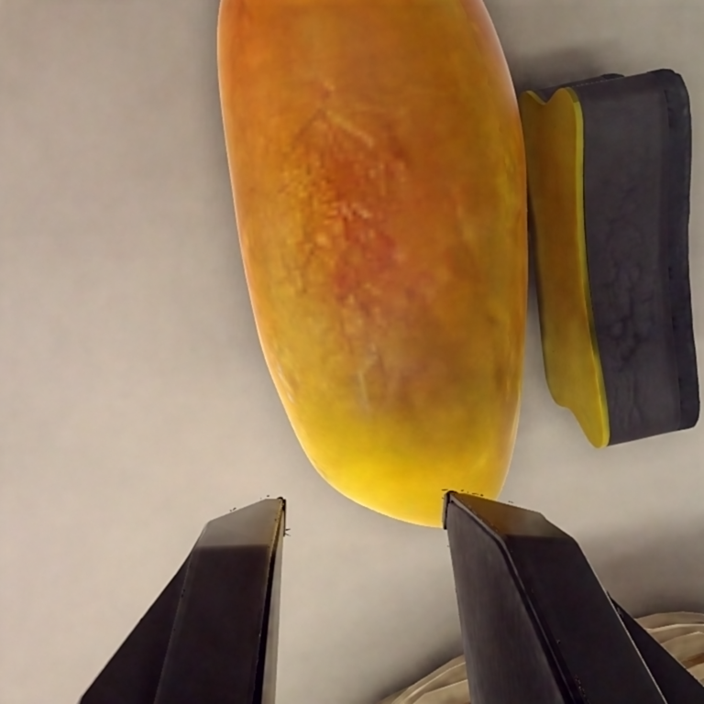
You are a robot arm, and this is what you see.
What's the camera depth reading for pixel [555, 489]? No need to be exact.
18 cm.
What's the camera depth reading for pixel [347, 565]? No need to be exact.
18 cm.
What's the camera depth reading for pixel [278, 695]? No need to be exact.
19 cm.
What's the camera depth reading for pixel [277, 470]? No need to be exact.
17 cm.
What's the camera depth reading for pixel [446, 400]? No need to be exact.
12 cm.
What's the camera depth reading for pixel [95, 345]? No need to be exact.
16 cm.
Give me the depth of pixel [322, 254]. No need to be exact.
11 cm.
